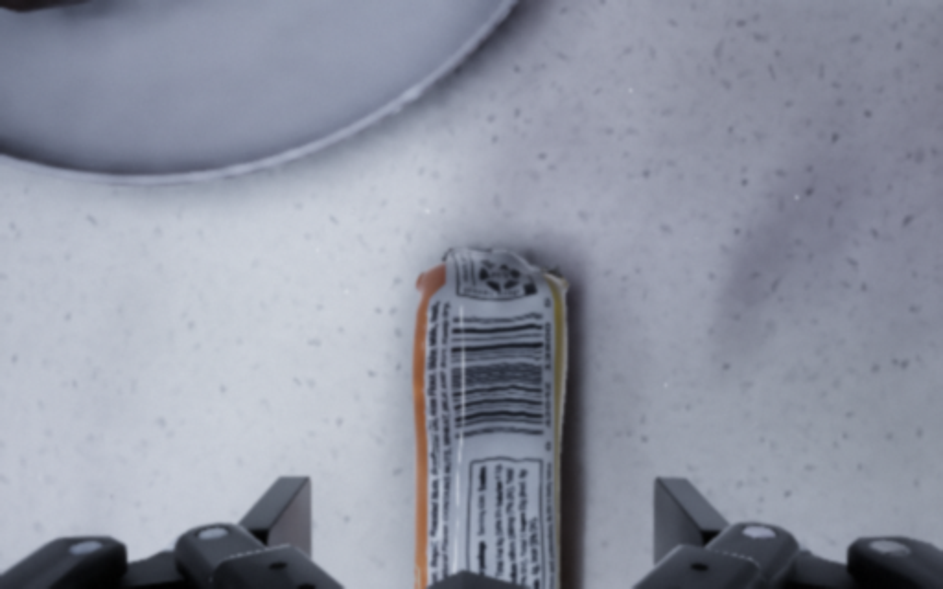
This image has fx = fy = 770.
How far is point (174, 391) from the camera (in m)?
0.235
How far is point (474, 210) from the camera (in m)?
0.232
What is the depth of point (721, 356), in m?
0.233
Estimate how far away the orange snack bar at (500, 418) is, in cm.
21.0
